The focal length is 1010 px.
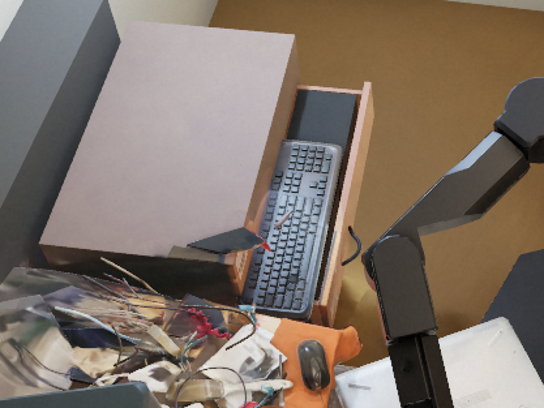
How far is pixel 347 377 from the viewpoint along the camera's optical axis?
1980 mm

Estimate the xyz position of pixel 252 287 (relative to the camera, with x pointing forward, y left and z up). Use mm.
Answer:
(2101, 38, -172)

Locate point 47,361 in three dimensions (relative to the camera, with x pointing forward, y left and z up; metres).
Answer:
(1.894, 0.404, -0.287)

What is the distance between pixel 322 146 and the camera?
2304mm

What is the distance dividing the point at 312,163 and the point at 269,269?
0.291 m

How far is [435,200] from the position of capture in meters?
1.688

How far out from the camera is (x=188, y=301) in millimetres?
1985

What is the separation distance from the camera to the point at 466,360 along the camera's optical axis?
1968 millimetres

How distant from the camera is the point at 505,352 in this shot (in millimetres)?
1968

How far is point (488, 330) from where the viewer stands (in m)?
2.003

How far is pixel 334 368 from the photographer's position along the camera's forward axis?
2.010m

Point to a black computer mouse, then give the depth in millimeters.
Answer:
(313,379), 1862 millimeters
